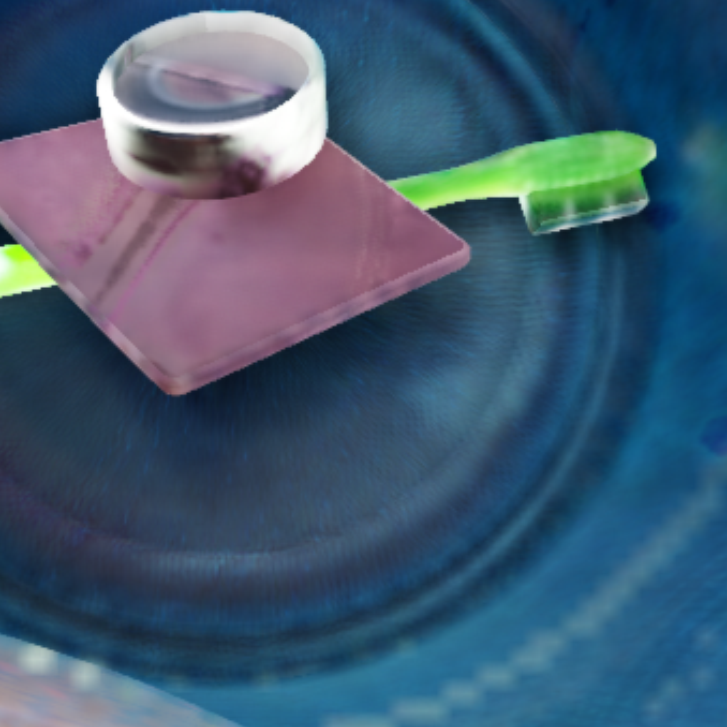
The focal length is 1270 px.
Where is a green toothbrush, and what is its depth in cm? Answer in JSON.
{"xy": [577, 168], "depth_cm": 26.6}
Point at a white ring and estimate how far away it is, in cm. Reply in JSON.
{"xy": [245, 101], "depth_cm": 26.5}
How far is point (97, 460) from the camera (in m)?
0.273
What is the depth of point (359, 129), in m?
0.294
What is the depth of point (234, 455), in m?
0.273
